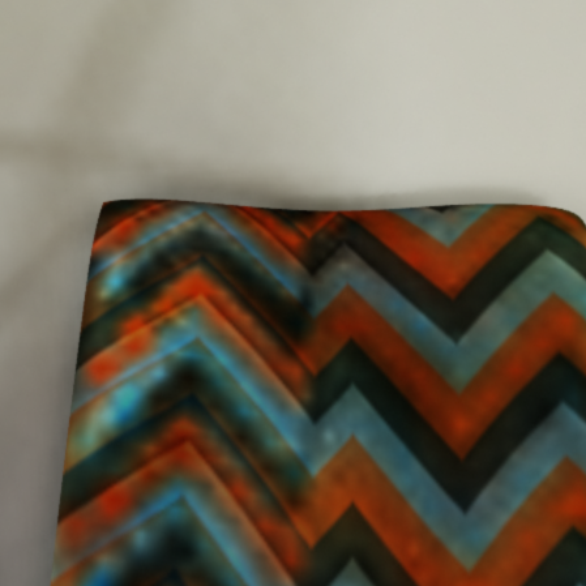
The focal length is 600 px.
The surface at (33, 355) lies at roughly 10.0 centimeters from the camera.
The photo places the surface at (290, 564) at a depth of 7.7 centimeters.
The photo places the surface at (552, 293) at a depth of 8.3 centimeters.
From where the picture was taken, the surface at (221, 578) is about 7.7 centimeters away.
Measured from the camera, the closer of the surface at (185, 256) and the surface at (101, 73) is the surface at (185, 256).
